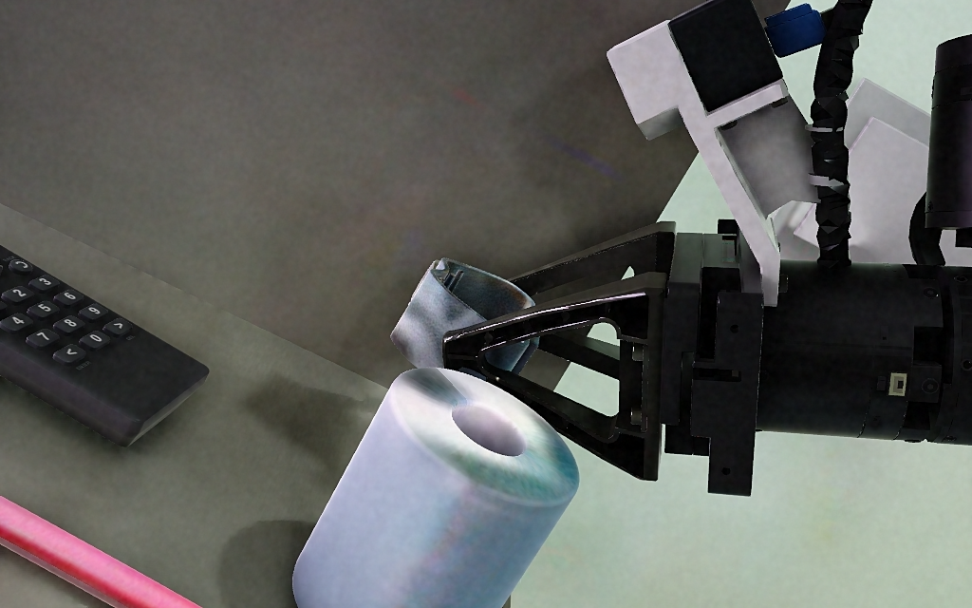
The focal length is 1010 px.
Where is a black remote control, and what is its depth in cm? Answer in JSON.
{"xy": [104, 390], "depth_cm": 29.2}
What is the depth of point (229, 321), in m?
0.399
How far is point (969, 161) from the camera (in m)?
0.303
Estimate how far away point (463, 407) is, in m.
0.281
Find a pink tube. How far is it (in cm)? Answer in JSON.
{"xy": [143, 590], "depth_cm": 24.7}
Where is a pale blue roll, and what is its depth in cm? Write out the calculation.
Location: (465, 522)
Endpoints: (346, 469), (527, 567)
Size in the image = √((527 - 346)² + (567 - 469)²) = 206 px
Physical size ≈ 5.5 cm
Distance from the camera = focal length · physical size / size in the image = 1010 · 5.5 / 206 = 27.0 cm
